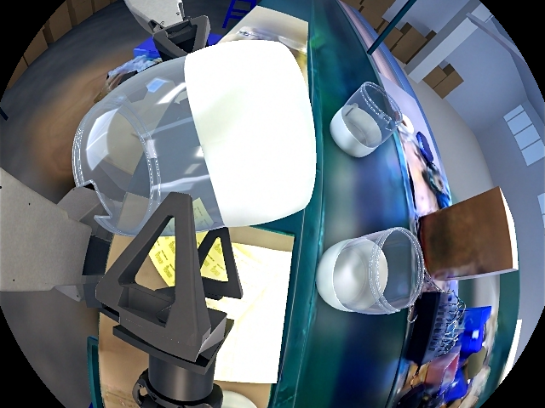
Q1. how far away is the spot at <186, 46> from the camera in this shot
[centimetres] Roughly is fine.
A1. 19 cm

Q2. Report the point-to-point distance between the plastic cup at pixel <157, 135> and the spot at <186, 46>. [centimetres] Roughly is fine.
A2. 21 cm

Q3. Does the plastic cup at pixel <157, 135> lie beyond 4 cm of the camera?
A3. yes

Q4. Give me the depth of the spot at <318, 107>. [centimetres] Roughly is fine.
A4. 58 cm

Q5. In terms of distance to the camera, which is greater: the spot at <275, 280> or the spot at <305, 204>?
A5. the spot at <275, 280>

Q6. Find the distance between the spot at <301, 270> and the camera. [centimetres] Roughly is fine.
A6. 40 cm

